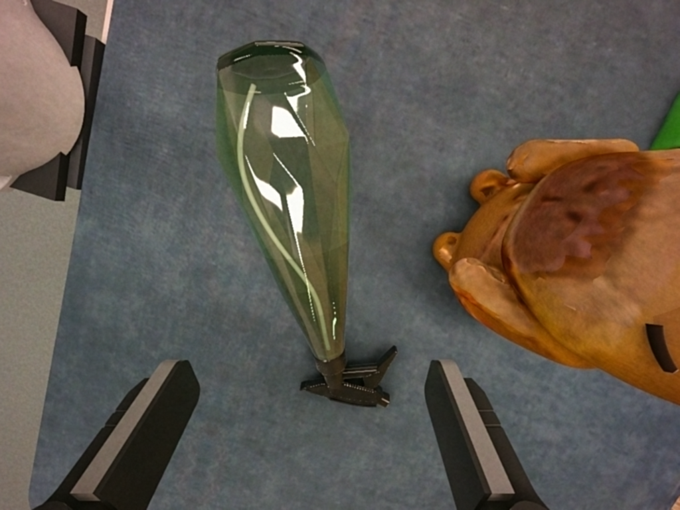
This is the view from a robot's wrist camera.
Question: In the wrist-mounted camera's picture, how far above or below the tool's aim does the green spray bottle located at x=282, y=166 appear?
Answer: Up: 5.4 cm.

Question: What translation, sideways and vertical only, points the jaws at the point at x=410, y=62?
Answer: Right: 7.2 cm, up: 11.8 cm.

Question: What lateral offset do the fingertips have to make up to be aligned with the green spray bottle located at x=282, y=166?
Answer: Left: 2.4 cm.

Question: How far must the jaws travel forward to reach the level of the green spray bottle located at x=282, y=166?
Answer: 9.5 cm.

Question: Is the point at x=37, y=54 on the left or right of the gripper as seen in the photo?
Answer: Left.

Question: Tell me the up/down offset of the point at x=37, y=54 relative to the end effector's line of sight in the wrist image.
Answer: Up: 12.2 cm.

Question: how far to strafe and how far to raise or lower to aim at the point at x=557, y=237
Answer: Right: 10.6 cm, up: 3.5 cm.

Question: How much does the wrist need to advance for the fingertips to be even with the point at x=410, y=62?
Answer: 21.5 cm.

